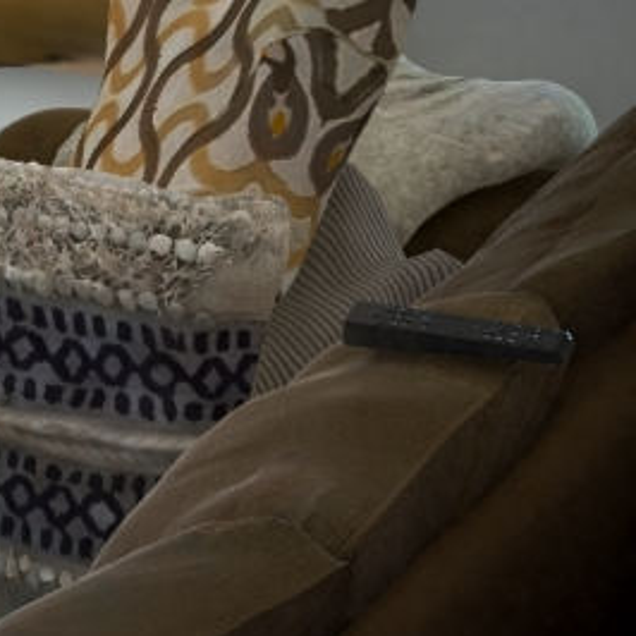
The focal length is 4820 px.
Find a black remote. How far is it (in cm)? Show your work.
Position in the image: (508, 343)
Edge pixels: (344, 322), (573, 347)
Apparent span = sqrt((573 - 344)^2 + (347 - 322)^2) = 230 px
Physical span: about 18.2 cm
Distance = focal length * physical span / apparent span = 4820 * 18.2 / 230 = 381.4 cm
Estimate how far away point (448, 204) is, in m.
4.667
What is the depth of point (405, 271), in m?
4.372
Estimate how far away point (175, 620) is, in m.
3.357
